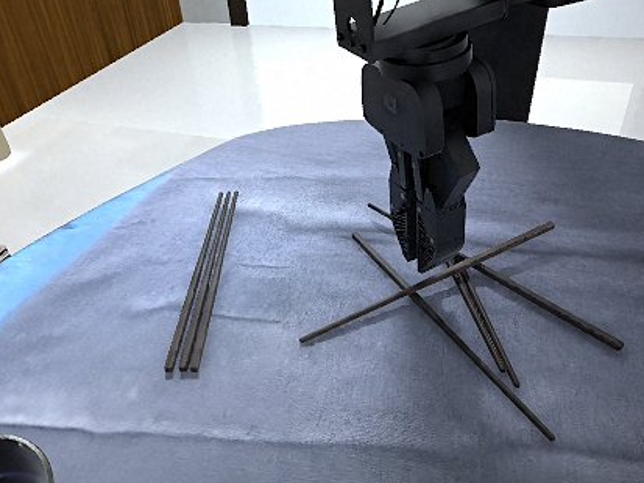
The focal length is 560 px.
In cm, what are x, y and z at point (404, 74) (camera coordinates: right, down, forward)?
(4.9, -10.0, 33.4)

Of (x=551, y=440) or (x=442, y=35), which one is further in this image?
(x=551, y=440)

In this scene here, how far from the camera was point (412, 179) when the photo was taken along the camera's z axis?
421 mm

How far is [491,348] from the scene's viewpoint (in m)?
0.417

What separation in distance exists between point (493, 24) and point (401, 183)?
1.619 feet

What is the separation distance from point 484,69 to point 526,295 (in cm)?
19.5

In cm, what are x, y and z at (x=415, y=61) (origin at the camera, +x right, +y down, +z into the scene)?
(5.4, -10.5, 33.0)

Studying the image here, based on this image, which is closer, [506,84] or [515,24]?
[515,24]

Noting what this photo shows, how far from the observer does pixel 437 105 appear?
0.332m

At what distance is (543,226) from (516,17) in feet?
1.380

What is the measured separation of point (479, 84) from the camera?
0.339 metres

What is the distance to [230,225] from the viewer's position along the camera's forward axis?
0.559 meters

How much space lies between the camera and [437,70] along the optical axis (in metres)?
0.329

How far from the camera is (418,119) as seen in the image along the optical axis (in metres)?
0.336

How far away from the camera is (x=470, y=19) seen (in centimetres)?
33.2

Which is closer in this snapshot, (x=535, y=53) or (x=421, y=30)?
(x=421, y=30)

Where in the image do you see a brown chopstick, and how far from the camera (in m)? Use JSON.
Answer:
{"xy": [178, 337], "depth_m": 0.437}
